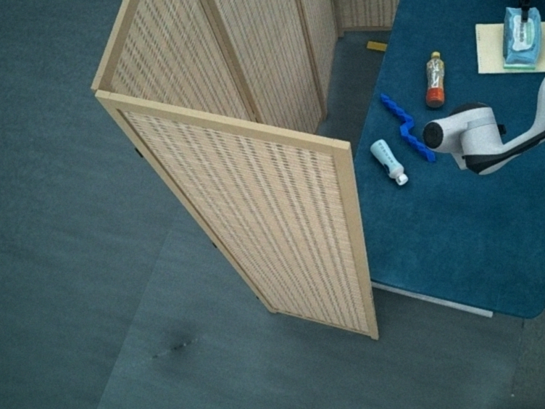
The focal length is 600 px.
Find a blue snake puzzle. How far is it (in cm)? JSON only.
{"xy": [404, 117], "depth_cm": 211.5}
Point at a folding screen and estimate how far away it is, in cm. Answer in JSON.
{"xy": [263, 178], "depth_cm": 129.5}
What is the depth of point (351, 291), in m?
1.971
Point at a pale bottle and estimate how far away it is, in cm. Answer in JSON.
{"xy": [386, 159], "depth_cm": 204.3}
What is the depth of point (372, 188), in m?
2.065
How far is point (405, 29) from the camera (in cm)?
229.8
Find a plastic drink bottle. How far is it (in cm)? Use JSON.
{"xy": [434, 80], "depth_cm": 213.0}
